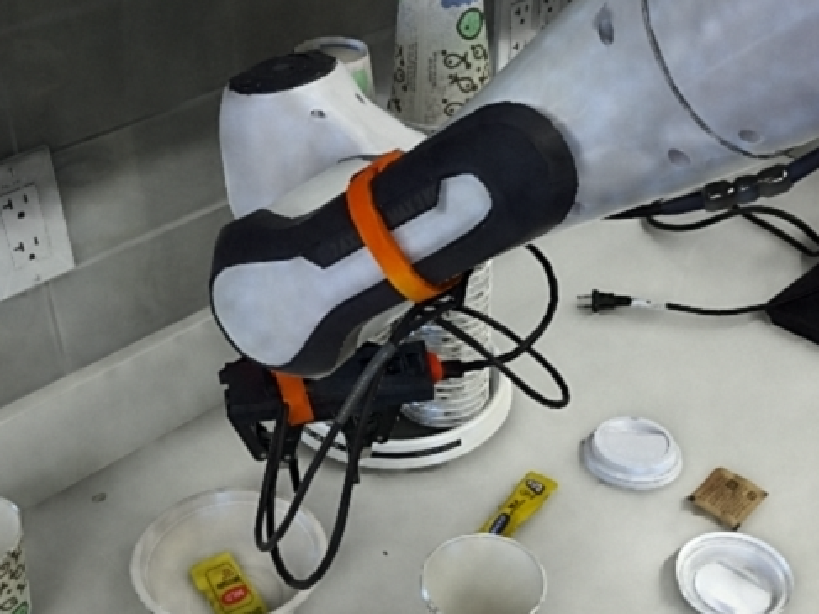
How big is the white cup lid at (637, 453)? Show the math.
Actual size ≈ 9.1 cm
Endpoints: (588, 437), (681, 468)
Size in pixels = sqrt((681 - 588)^2 + (468 - 437)^2) = 98 px
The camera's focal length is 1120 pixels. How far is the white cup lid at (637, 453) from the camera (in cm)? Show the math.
Distance = focal length * actual size / size in pixels = 1120 * 9.1 / 98 = 104.0 cm
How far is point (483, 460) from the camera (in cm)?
104.7
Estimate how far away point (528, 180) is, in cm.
47.3
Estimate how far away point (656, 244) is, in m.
1.35
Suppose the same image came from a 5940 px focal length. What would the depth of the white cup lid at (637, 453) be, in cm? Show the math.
Distance = focal length * actual size / size in pixels = 5940 * 9.1 / 98 = 551.6 cm
